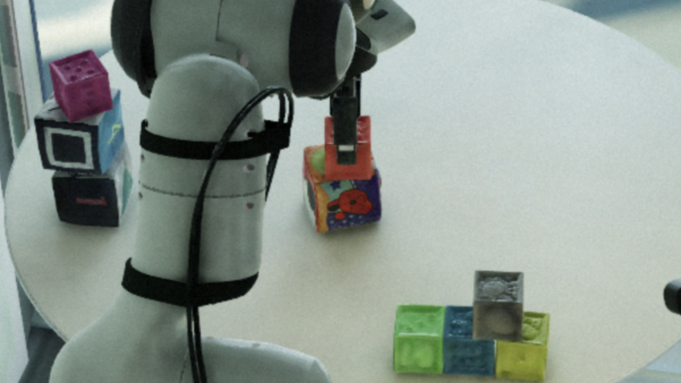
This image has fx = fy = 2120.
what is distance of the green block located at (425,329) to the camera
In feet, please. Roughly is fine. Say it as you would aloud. Eight feet
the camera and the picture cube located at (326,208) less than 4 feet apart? No
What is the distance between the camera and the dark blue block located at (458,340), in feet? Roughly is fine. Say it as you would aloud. Eight feet
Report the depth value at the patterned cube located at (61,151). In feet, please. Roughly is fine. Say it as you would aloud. Eight feet
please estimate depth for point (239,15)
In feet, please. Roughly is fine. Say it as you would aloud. Six feet
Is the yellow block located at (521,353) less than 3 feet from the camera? No
